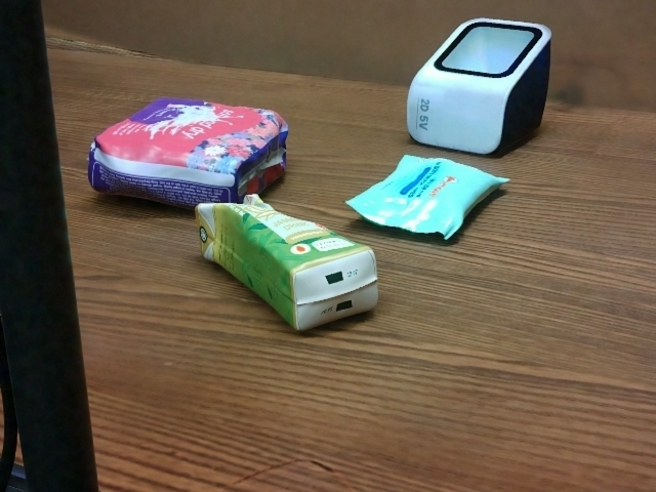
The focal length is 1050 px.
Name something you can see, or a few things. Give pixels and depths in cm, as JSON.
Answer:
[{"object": "barcode scanner", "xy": [513, 66], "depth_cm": 86.8}, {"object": "light blue packet", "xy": [435, 207], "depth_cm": 69.7}, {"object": "yellow green drink carton", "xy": [276, 249], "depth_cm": 57.0}]

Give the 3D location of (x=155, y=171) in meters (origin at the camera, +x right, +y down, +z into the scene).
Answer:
(-0.119, -0.051, 0.725)

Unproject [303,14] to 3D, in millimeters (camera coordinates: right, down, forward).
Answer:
(-26, -249, 1127)

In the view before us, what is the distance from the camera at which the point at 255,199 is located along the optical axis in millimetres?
648

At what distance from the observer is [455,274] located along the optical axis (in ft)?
2.10

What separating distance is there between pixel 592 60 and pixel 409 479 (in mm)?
660

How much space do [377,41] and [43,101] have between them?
827mm

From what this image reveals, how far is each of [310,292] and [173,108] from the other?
1.017 ft

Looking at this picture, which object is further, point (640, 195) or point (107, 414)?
point (640, 195)

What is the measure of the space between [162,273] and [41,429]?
311 mm

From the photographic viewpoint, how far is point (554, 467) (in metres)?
0.45

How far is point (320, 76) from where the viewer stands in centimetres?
114.1

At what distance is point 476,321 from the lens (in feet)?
1.91

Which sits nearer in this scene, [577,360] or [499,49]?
[577,360]

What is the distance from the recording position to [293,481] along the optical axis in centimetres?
44.1

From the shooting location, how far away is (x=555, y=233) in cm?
70.4

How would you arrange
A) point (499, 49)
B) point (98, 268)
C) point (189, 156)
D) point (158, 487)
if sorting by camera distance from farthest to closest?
point (499, 49)
point (189, 156)
point (98, 268)
point (158, 487)

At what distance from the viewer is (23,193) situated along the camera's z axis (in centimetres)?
30.4
